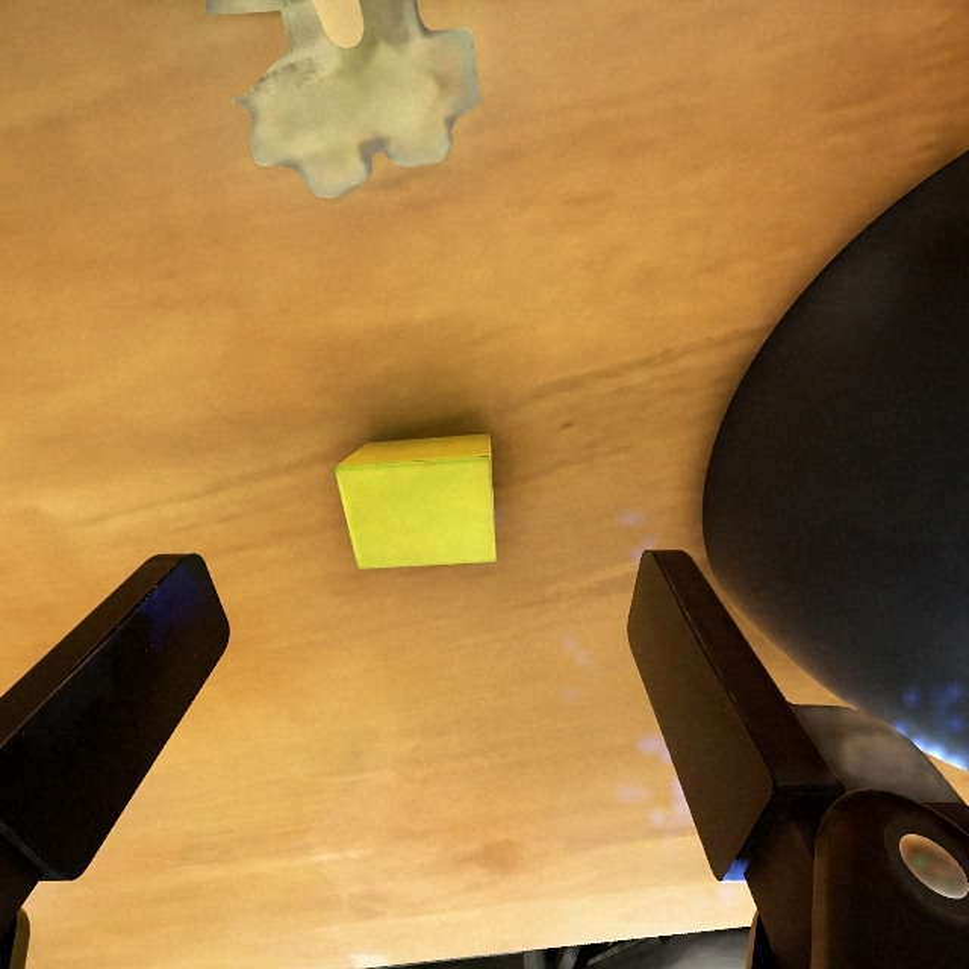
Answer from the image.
Question: how much sideways and how much vertical for the gripper to target the point at column 143, row 84
No need to be exact.
Answer: left: 0.06 meters and up: 0.08 meters

Question: How far are the gripper fingertips from the yellow cube block? No need to be exact.
Answer: about 0.02 meters

Question: What's the left-right, up-down, front-back correction to get the jaws on the point at column 386, row 77? No need to be exact.
Answer: left: 0.01 meters, up: 0.08 meters and forward: 0.04 meters

Question: From where the fingers are now, what move reaches the point at column 571, row 910? Give all three directions. No need to be exact.
Answer: right: 0.06 meters, down: 0.30 meters and forward: 0.04 meters

Question: What's the approach-axis offset to the point at column 143, row 84 from the fingertips? No need to be exact.
Answer: about 0.04 meters

